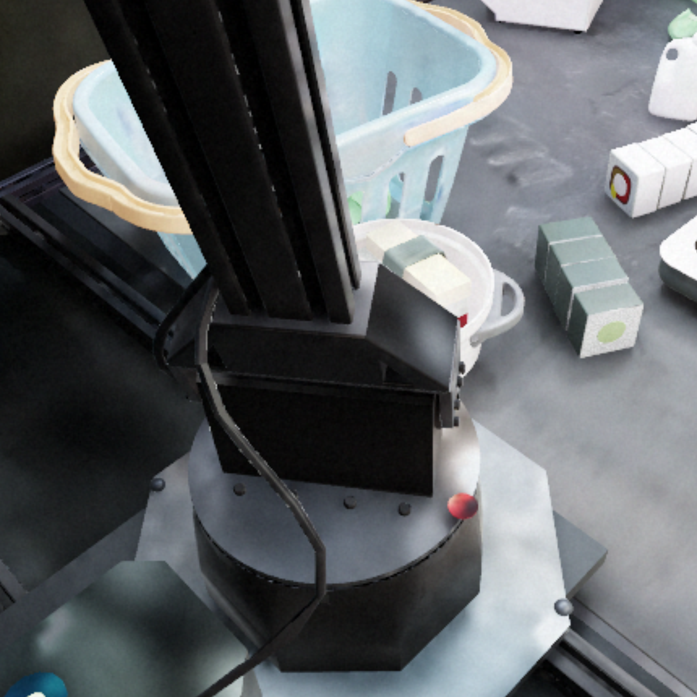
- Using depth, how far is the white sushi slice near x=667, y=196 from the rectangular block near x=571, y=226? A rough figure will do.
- 11 cm.
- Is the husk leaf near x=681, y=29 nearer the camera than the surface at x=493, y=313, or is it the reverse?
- The surface at x=493, y=313.
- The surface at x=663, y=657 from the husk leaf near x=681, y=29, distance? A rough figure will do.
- 64 cm.
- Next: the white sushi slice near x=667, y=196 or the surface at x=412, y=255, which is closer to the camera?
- The surface at x=412, y=255.
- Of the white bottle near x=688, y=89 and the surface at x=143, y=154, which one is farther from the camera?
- The white bottle near x=688, y=89.
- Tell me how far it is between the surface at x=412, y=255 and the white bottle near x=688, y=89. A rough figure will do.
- 34 cm.
